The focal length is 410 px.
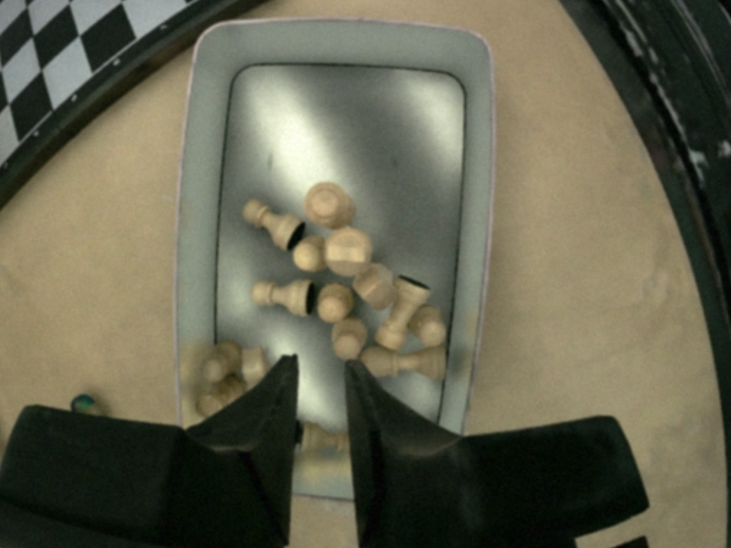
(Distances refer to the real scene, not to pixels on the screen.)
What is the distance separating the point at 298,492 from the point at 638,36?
0.294 m

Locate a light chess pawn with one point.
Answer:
[353,341]

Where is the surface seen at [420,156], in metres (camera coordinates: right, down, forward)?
(0.026, -0.054, 0.181)

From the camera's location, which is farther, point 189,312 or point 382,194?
point 382,194

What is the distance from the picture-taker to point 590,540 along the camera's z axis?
208 millimetres

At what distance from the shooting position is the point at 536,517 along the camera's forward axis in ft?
0.100

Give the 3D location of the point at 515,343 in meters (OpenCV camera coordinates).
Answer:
(0.076, 0.035, 0.194)

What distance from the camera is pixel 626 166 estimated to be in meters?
0.184

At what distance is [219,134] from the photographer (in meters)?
0.174

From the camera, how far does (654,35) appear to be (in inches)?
6.70

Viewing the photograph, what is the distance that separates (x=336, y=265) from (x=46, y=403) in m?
0.227

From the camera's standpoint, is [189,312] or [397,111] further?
[397,111]

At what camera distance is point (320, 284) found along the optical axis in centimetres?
18.8

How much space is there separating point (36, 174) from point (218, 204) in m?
0.134

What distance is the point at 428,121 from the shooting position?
0.180m

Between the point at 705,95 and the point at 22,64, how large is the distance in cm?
42.0

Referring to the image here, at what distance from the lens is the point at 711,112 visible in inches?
6.85

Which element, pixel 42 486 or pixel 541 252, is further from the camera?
pixel 541 252
